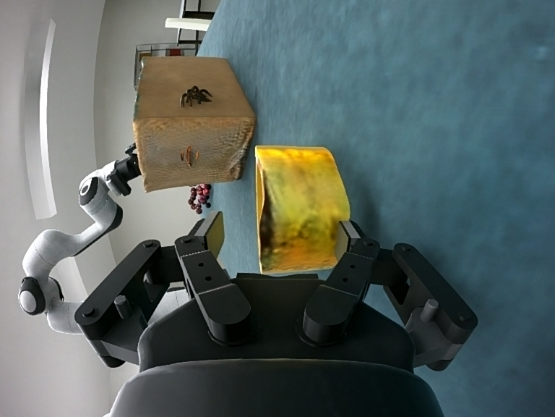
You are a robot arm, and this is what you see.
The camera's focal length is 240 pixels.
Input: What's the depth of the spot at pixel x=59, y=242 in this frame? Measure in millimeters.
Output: About 528 mm.
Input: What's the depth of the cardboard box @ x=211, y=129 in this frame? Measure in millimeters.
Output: About 284 mm.
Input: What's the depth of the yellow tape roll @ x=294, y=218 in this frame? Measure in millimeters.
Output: About 132 mm.
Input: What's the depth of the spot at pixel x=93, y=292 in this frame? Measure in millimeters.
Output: About 66 mm.
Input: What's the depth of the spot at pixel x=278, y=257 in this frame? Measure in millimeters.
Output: About 140 mm.
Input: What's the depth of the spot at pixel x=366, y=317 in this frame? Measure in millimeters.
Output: About 66 mm.
